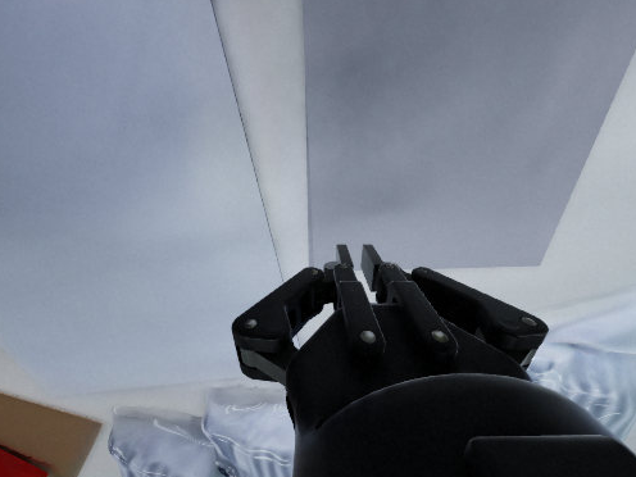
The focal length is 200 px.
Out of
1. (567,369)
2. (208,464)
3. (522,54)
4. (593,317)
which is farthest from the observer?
(208,464)

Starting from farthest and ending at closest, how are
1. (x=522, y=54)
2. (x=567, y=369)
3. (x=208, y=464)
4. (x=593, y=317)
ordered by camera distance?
(x=208, y=464) > (x=593, y=317) > (x=567, y=369) > (x=522, y=54)

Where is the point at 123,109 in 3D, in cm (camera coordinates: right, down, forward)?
(-20.2, -13.4, 21.7)

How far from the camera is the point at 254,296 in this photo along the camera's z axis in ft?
0.997

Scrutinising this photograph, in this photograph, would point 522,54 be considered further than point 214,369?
No

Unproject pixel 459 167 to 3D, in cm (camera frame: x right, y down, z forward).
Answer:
(16.8, -8.4, 23.7)

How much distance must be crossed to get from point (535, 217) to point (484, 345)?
299 millimetres

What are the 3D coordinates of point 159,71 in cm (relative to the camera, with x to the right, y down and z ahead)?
(-15.6, -16.5, 20.5)

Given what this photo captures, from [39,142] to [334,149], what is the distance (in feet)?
1.058

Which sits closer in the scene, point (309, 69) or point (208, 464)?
point (309, 69)

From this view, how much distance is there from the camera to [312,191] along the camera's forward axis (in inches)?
9.76

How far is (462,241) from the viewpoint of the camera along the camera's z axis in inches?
10.71

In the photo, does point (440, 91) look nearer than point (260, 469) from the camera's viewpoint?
Yes

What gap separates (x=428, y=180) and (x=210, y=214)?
272 millimetres

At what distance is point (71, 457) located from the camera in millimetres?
463

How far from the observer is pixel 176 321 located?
1.050 feet

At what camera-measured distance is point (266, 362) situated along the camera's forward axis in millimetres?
78

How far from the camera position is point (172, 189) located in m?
0.247

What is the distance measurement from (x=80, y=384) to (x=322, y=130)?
23.37 inches

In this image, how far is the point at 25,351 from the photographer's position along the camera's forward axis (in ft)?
1.121

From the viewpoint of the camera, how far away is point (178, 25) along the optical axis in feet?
0.631

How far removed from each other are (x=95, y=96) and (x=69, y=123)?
1.72 inches

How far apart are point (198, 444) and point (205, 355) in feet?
0.698
